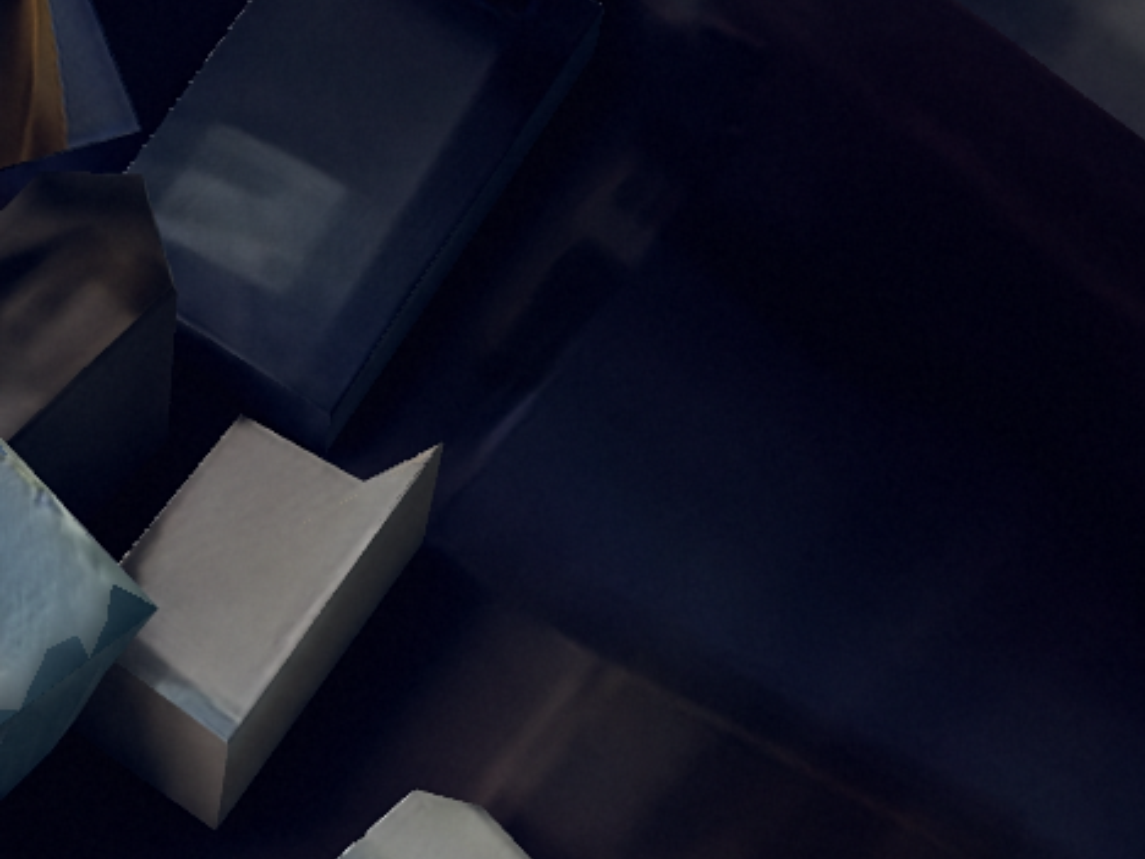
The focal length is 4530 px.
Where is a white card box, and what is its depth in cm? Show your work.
Pixel: (189, 720)
Edges: (120, 763), (333, 465)
Size in the image = √((333 − 120)² + (763 − 465)²) = 366 px
Actual size ≈ 8.4 cm
Depth = focal length × actual size ÷ size in the image = 4530 × 8.4 ÷ 366 = 104.0 cm
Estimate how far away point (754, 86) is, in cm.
116.6
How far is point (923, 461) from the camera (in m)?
1.117
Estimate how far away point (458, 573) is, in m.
1.079
